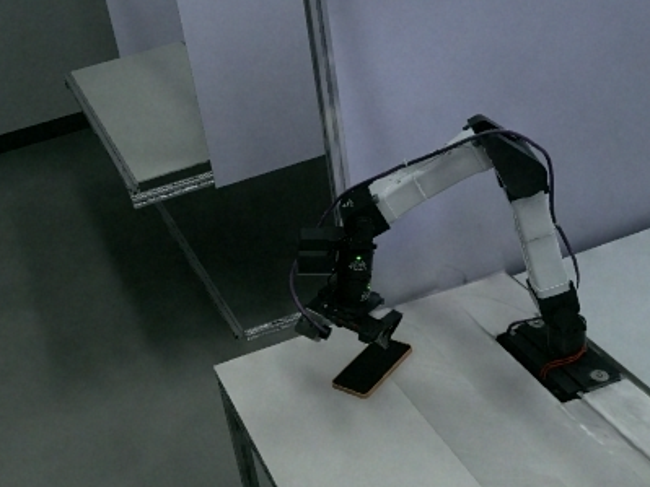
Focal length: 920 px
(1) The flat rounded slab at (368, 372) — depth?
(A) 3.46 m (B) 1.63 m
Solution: B
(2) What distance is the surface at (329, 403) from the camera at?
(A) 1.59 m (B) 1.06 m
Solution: A
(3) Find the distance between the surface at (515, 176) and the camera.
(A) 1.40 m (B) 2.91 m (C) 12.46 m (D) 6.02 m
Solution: A
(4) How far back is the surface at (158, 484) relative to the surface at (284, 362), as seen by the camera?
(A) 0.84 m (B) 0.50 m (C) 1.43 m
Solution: A
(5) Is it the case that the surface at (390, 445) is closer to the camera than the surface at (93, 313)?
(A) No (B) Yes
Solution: B
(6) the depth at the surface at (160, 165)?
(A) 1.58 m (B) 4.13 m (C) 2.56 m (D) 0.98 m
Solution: C
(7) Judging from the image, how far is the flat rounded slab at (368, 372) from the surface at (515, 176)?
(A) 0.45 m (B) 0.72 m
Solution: A
